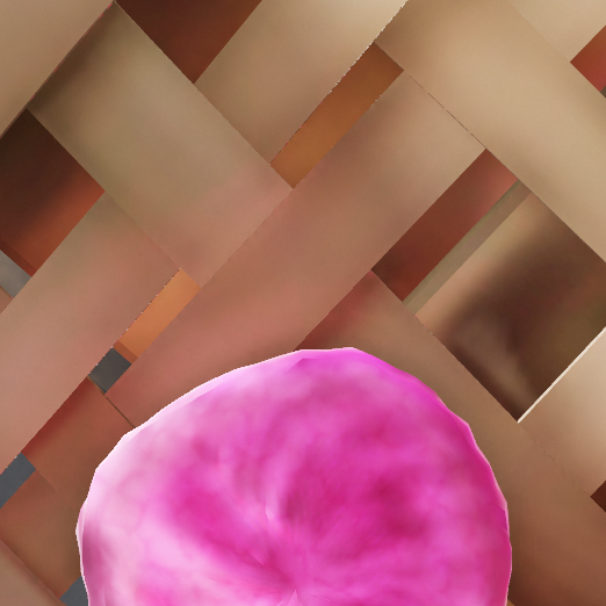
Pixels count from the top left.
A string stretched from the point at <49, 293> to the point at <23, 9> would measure 4.0 centimetres.
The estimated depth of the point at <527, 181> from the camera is 17.2 centimetres.
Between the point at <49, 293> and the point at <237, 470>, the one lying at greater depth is the point at <49, 293>.
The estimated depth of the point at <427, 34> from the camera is 17.1 centimetres.
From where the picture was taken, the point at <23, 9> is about 17.2 centimetres away.
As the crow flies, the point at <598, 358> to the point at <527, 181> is 2.8 centimetres.
